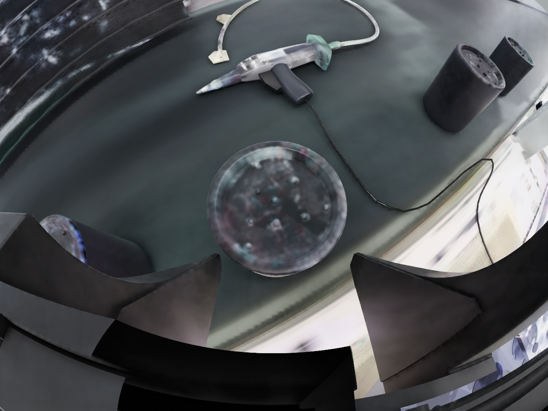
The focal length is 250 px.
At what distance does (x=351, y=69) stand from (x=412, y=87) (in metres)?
0.089

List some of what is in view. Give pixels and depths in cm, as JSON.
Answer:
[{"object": "black cord", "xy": [398, 210], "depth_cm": 22.2}, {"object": "black cylinder", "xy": [269, 183], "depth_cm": 13.3}, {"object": "grey glue gun", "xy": [257, 66], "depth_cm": 25.2}]

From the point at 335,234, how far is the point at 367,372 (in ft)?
0.439

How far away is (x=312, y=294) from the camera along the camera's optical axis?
0.203 meters

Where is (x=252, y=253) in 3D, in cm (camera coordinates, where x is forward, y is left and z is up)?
(12.2, 1.1, -2.4)

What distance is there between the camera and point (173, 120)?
10.10 inches

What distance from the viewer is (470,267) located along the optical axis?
18.1cm

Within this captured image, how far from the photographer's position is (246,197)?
0.131 metres

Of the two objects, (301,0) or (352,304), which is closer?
(352,304)

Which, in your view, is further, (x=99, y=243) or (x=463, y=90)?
(x=463, y=90)

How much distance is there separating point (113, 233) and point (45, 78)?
24.8 centimetres

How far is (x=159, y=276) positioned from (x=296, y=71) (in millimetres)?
287

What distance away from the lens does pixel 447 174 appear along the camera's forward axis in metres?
0.238

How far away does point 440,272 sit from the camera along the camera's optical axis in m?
0.070

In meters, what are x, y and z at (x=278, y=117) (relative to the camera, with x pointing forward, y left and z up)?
(0.256, -0.004, 0.095)

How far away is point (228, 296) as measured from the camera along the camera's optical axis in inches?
7.96

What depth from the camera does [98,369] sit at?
0.011m

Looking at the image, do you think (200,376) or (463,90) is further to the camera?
(463,90)
